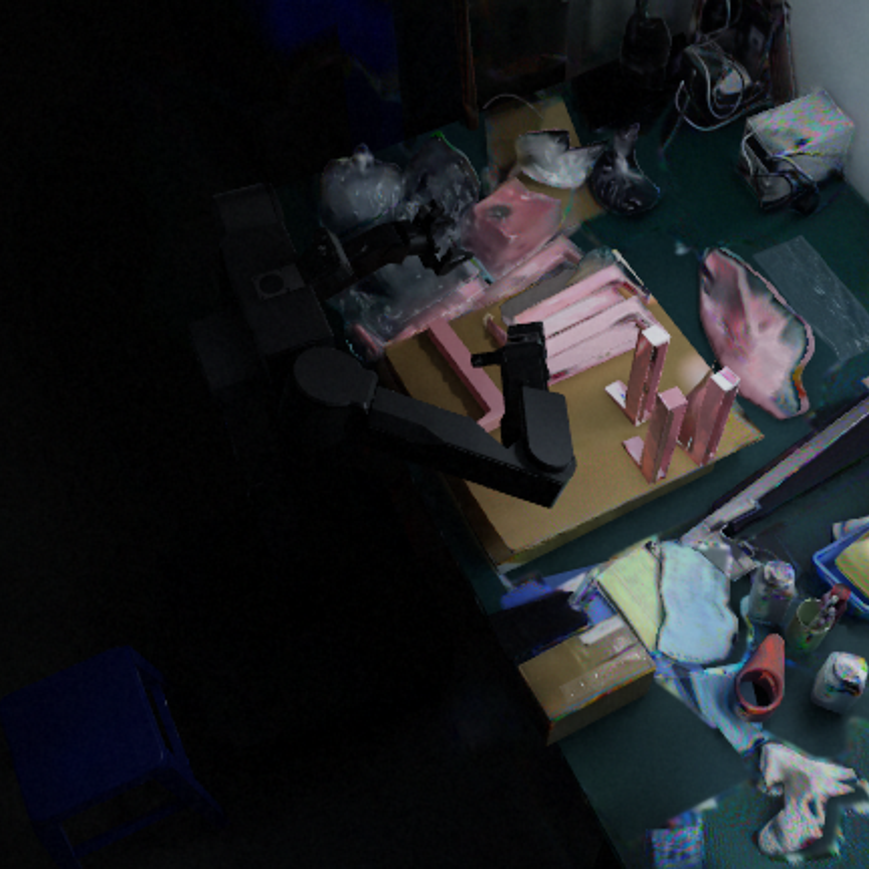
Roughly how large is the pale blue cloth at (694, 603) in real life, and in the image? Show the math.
True size ≈ 23.2 cm
Opposite edges: (691, 547), (698, 663)
Apparent size = √((698 − 691)² + (663 − 547)²) = 116 px
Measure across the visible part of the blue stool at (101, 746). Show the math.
True size ≈ 40.9 cm
Opposite edges: (70, 666), (134, 832)
Apparent size = √((134 − 70)² + (832 − 666)²) = 178 px
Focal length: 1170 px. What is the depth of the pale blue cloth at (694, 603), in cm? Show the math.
Depth = focal length × true size / apparent size = 1170 × 23.2 / 116 = 234.0 cm
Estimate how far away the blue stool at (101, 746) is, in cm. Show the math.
Depth = focal length × true size / apparent size = 1170 × 40.9 / 178 = 268.8 cm
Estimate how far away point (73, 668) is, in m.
2.56
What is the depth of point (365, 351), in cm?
258.4
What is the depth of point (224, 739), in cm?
268.2
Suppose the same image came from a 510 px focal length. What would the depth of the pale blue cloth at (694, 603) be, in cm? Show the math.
Depth = focal length × true size / apparent size = 510 × 23.2 / 116 = 102.0 cm
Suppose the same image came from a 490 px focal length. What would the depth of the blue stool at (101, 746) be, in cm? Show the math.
Depth = focal length × true size / apparent size = 490 × 40.9 / 178 = 112.6 cm
